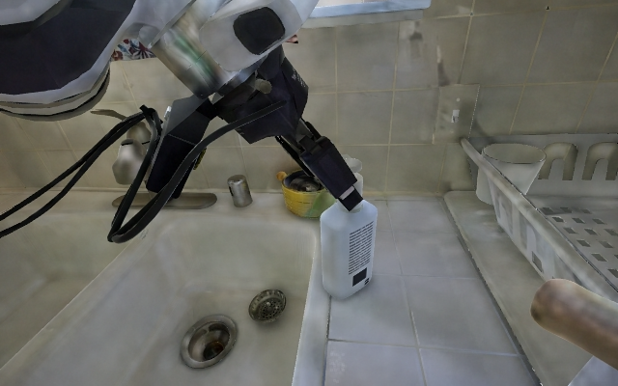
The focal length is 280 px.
the surface at (329, 118) depth value	22.3 in
the white dish rack at (521, 207) depth estimate	13.4 in
the white dish rack at (521, 207) distance from the rolling pin at (599, 322)	11.4 in
the white soap bottle at (347, 257)-to-steel sink strainer at (271, 313) depth gap	9.4 in
